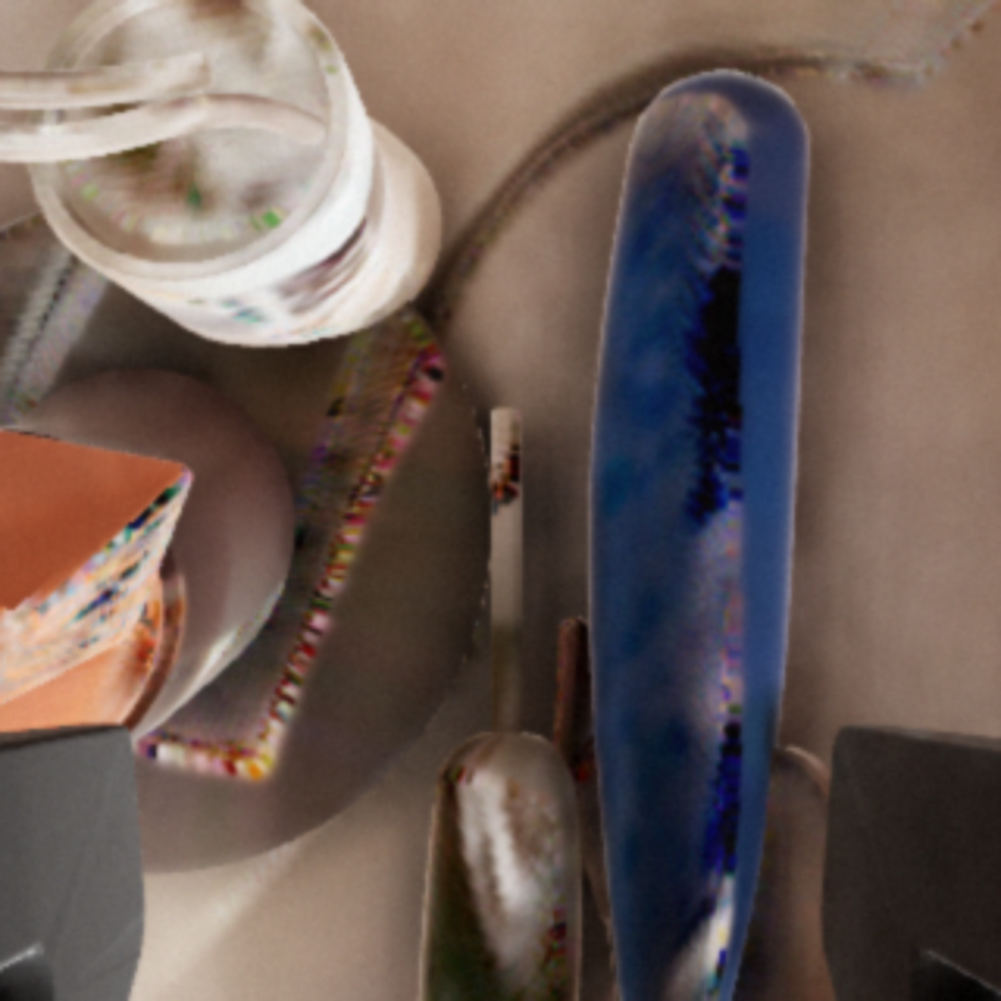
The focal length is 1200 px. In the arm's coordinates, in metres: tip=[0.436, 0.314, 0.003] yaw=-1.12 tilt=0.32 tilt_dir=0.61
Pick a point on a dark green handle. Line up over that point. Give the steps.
Dark green handle: pixel (486, 792)
Spot straight below the gripper: (514, 715)
Error right in the picture ≈ -0.003 m
Error up in the picture ≈ -0.007 m
Picture right, in the arm's axes = (cos(yaw), sin(yaw)) = (cos(-1.12), sin(-1.12)) = (0.436, -0.900)
Picture up, in the arm's axes = (-sin(yaw), cos(yaw)) = (0.900, 0.436)
Move = error right × picture right + error up × picture up = -0.003 × (0.436, -0.900) + (-0.007) × (0.900, 0.436) = (-0.008, 0.000) m
Target = tip + move = (0.436, 0.314) + (-0.008, 0.000) = (0.428, 0.314) m
Length of the move = √((-0.008)² + 0.000²) = 0.008 m
Lined up to begin with (within 0.02 m)? 0.008 < 0.02, so yes
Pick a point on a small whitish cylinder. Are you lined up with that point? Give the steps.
Small whitish cylinder: pixel (317, 201)
Spot straight below the gripper: (514, 715)
Error right in the picture ≈ -0.016 m
Error up in the picture ≈ 0.047 m
Picture right, in the arm's axes = (cos(yaw), sin(yaw)) = (cos(-1.12), sin(-1.12)) = (0.436, -0.900)
Picture up, in the arm's axes = (-sin(yaw), cos(yaw)) = (0.900, 0.436)
Move = error right × picture right + error up × picture up = -0.016 × (0.436, -0.900) + 0.047 × (0.900, 0.436) = (0.035, 0.035) m
Target = tip + move = (0.436, 0.314) + (0.035, 0.035) = (0.471, 0.349) m
Length of the move = √(0.035² + 0.035²) = 0.049 m
Lined up (within 0.02 m)? 0.049 ≥ 0.02, so no
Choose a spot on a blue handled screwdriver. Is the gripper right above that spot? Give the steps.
Blue handled screwdriver: pixel (699, 254)
Spot straight below the gripper: (514, 715)
Error right in the picture ≈ 0.020 m
Error up in the picture ≈ 0.050 m
Picture right, in the arm's axes = (cos(yaw), sin(yaw)) = (cos(-1.12), sin(-1.12)) = (0.436, -0.900)
Picture up, in the arm's axes = (-sin(yaw), cos(yaw)) = (0.900, 0.436)
Move = error right × picture right + error up × picture up = 0.020 × (0.436, -0.900) + 0.050 × (0.900, 0.436) = (0.054, 0.004) m
Target = tip + move = (0.436, 0.314) + (0.054, 0.004) = (0.490, 0.318) m
Length of the move = √(0.054² + 0.004²) = 0.054 m
Lined up (within 0.02 m)? 0.054 ≥ 0.02, so no
